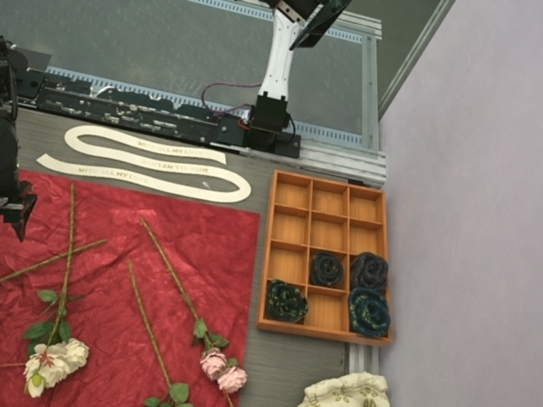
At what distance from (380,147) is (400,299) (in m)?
0.455

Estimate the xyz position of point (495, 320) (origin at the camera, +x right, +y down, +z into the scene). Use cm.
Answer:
(30.2, 15.8, 62.8)

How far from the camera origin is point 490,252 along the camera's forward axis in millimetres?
668

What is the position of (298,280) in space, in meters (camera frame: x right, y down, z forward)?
(0.055, 0.159, 0.961)

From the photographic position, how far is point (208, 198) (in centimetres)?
101.3

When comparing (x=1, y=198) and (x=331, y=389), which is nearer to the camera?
(x=1, y=198)

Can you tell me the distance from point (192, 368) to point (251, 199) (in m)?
0.379

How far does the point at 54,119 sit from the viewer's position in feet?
3.392

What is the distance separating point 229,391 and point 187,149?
532mm

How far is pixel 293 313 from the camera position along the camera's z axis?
0.855 meters

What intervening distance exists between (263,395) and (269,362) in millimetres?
58

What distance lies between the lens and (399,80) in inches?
47.89

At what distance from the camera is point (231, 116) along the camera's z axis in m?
1.135

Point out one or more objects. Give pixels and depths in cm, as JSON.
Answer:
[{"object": "pale pink rose stem", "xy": [212, 368], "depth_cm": 80.7}, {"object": "cream rose stem", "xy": [42, 360], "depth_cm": 71.2}, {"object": "dark teal cloth roll", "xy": [372, 309], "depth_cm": 90.6}]

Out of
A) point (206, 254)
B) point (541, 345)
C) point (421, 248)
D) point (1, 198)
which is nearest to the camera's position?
point (541, 345)

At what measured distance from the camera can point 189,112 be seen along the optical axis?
1113mm

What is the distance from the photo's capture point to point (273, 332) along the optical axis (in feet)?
2.961

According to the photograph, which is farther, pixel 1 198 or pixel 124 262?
pixel 124 262
